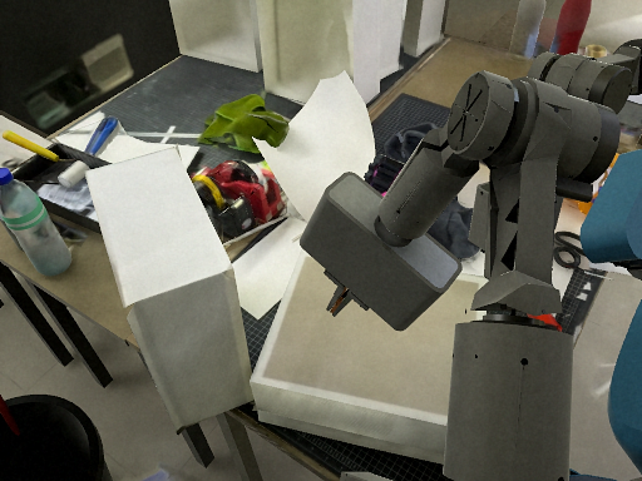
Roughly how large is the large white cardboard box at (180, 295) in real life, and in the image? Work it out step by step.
True size ≈ 39.4 cm
Edge pixels: (140, 156), (215, 415)
Size in the image = √((215 − 140)² + (415 − 156)²) = 270 px
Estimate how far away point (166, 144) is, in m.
1.31
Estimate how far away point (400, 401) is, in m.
0.73
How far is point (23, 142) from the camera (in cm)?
122.3
